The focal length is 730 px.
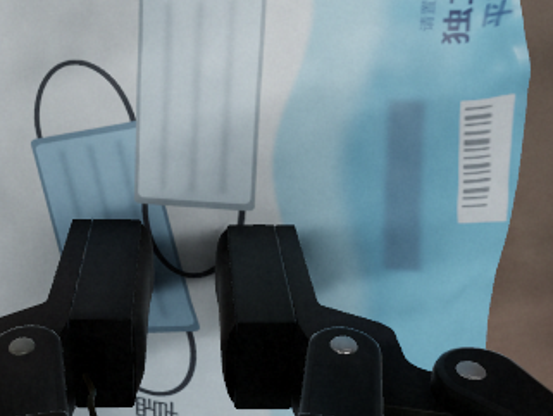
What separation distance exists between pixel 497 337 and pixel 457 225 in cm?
18.1

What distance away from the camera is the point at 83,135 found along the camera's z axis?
0.496 feet

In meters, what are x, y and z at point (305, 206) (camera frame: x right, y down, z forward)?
(0.006, -0.001, 0.163)

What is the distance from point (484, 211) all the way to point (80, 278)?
0.090 meters

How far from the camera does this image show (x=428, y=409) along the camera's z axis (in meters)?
0.113

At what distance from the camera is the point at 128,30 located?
0.467ft

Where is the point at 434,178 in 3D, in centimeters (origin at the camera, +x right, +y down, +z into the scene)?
(3.3, -0.7, 16.2)

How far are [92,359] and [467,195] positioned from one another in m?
0.087

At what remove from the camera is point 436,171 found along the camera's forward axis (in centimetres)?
16.1

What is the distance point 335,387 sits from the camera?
0.357 ft

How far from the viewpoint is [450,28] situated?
0.483ft

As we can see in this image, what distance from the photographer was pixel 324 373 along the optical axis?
0.112 meters

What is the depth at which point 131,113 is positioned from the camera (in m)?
0.150

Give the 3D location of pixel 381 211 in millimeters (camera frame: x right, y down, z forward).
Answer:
(23, 1, 165)

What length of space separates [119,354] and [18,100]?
57 mm

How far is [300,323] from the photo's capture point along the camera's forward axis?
0.130m

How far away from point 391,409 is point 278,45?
73 millimetres
